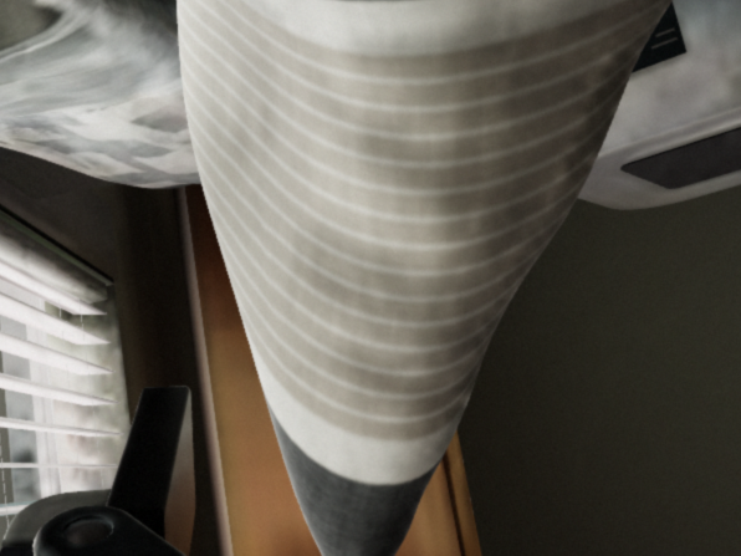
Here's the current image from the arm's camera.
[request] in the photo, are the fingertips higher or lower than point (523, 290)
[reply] lower
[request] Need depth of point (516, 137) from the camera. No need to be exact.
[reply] 8 in
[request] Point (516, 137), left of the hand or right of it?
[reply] right
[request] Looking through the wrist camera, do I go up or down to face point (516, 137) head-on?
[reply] up
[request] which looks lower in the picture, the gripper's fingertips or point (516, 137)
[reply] the gripper's fingertips
